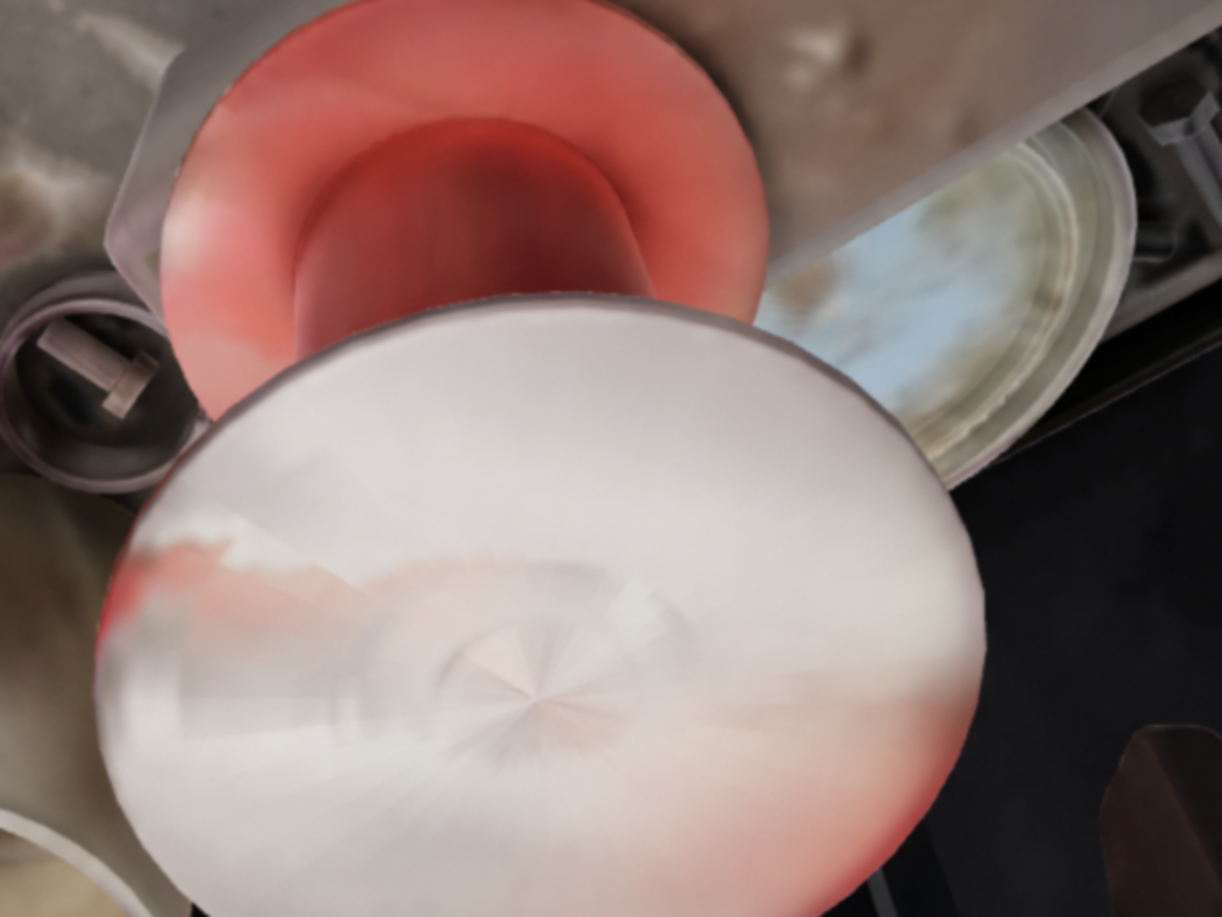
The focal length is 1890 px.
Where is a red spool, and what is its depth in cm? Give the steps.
Position in the image: (537, 409)
Opposite edges: (97, 733), (791, 340)
Span in the image = √((791 − 97)² + (733 − 340)²) = 798 px
Physical span ≈ 4.9 cm
Depth = focal length × physical span ÷ span in the image = 1890 × 4.9 ÷ 798 = 11.6 cm
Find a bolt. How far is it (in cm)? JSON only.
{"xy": [124, 385], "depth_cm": 29.5}
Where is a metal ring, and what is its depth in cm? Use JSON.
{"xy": [7, 403], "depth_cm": 29.7}
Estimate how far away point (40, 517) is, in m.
0.303
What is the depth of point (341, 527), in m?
0.112
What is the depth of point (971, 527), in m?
0.523
